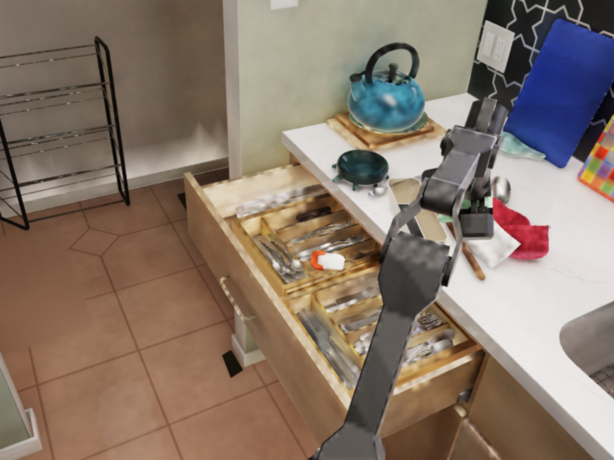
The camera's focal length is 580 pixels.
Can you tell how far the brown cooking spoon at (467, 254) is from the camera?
1.19 meters
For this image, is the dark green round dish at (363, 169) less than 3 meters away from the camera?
yep
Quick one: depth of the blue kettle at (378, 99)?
1.47 meters
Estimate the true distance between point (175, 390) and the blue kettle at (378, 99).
1.20 meters
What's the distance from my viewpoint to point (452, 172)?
0.72 meters
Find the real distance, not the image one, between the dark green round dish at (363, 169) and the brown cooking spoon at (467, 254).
0.35 meters
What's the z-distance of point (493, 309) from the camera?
1.08 meters
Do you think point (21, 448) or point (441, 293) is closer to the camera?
point (441, 293)
